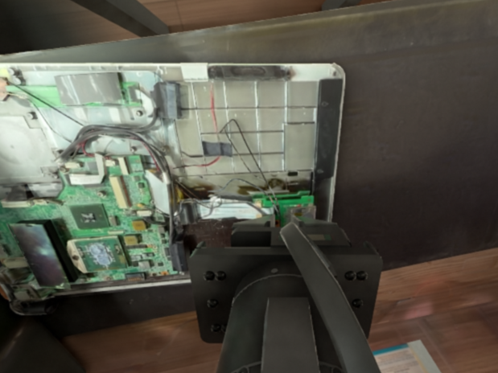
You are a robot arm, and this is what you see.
Input: Checking alignment with pixel column 494, row 339: does the arm go left or right? Tell me briefly.
Output: right
Input: how far to strafe and how far to raise or lower to aim at pixel column 453, row 357
[millimetres] Answer in a sentence.
Output: Correction is 245 millimetres right and 227 millimetres down.
